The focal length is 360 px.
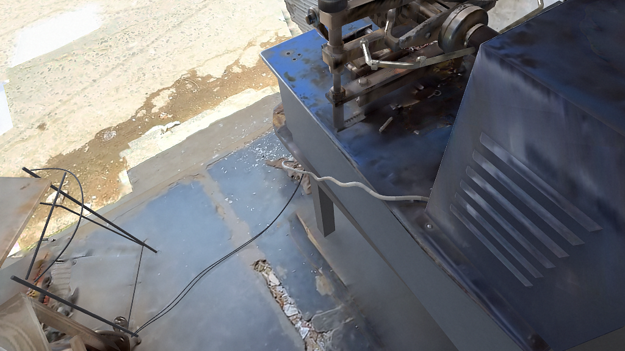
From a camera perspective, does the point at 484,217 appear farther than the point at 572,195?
Yes

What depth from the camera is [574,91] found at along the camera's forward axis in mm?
240

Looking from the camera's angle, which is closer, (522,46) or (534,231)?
(522,46)

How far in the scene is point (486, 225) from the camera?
1.233 feet

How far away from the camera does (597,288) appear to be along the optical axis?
0.289m

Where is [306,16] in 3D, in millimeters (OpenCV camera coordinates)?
(-8, -211, 484)

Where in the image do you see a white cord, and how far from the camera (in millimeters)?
[300, 172], 781 millimeters

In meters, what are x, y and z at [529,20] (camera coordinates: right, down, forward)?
(0.172, -0.123, 0.288)

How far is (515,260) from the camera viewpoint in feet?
1.190

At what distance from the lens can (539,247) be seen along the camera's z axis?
1.063 feet

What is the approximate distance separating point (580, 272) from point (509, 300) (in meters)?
0.123

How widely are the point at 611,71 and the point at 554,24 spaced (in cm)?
6.1

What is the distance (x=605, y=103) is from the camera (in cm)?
23.2

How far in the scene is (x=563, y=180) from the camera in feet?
0.883

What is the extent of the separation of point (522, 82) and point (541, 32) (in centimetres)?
5.3

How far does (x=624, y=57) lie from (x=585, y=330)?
0.760 feet

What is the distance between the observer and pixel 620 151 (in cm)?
22.3

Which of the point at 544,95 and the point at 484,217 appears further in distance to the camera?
the point at 484,217
